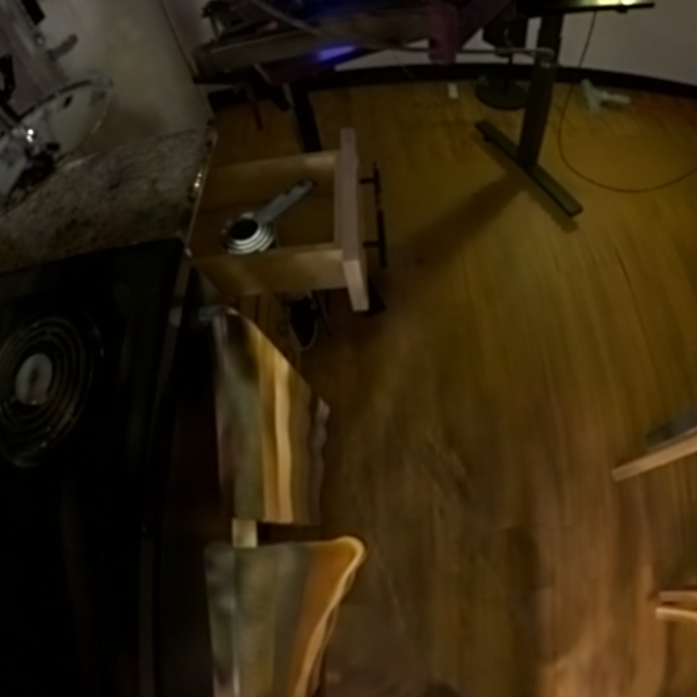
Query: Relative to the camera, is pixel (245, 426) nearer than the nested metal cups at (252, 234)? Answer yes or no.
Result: yes
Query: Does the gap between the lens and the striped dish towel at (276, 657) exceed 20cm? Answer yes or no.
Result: yes
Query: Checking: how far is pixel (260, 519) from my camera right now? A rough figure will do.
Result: 34cm
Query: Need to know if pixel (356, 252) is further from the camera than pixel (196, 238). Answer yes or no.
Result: no
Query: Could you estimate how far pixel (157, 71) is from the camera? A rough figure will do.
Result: 140cm
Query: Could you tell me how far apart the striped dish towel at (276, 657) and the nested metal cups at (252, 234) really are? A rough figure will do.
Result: 50cm
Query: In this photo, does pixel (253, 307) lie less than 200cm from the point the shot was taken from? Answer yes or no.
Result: yes
